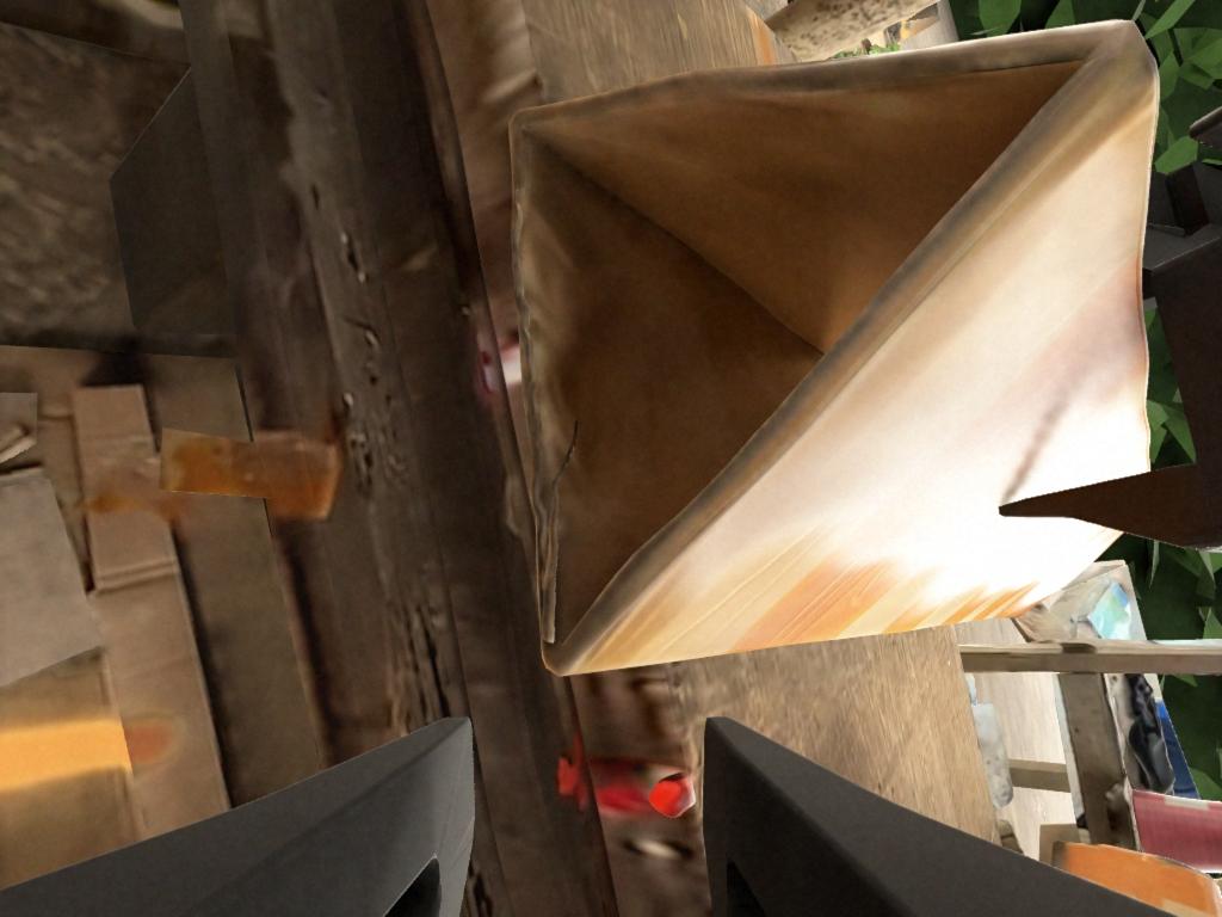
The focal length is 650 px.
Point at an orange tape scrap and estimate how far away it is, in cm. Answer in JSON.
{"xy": [227, 466], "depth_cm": 22.6}
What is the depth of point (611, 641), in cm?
12.9
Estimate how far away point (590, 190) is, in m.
0.189
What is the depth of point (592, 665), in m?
0.133
